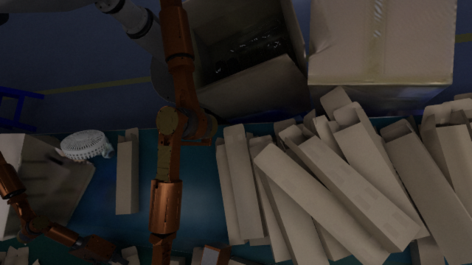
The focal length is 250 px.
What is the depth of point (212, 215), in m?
0.802
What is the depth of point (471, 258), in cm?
42.3
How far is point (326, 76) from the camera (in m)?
0.670
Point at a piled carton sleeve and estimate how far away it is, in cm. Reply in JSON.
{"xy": [363, 205], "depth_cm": 46.6}
